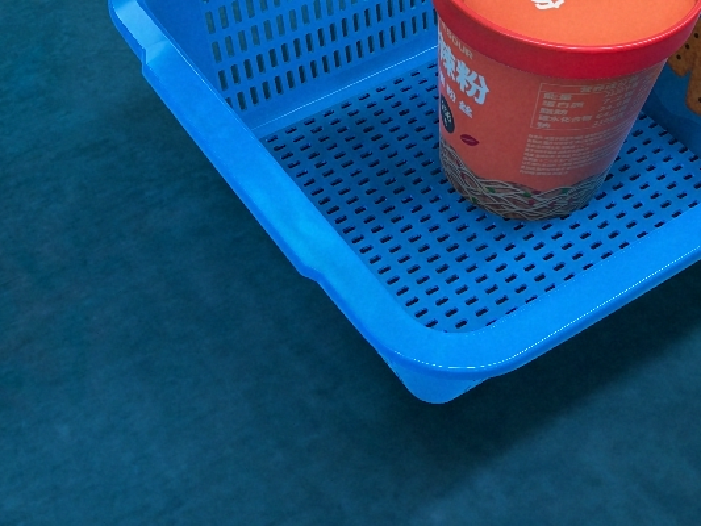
**Question:** Find the depth of the blue basket located at 459,363.
(1) 89 cm
(2) 62 cm
(3) 43 cm
(4) 30 cm
**Answer:** (4) 30 cm

**Question:** Find the depth of the point at 520,21.
(1) 127 cm
(2) 69 cm
(3) 233 cm
(4) 38 cm
**Answer:** (4) 38 cm

**Question:** Find the depth of the point at 464,63.
(1) 65 cm
(2) 40 cm
**Answer:** (2) 40 cm

**Question:** Find the depth of the point at 307,176.
(1) 101 cm
(2) 49 cm
**Answer:** (2) 49 cm

**Question:** Find the depth of the point at 442,199.
(1) 105 cm
(2) 229 cm
(3) 48 cm
(4) 500 cm
**Answer:** (3) 48 cm

**Question:** Find the depth of the point at 425,97.
(1) 25 cm
(2) 52 cm
**Answer:** (2) 52 cm

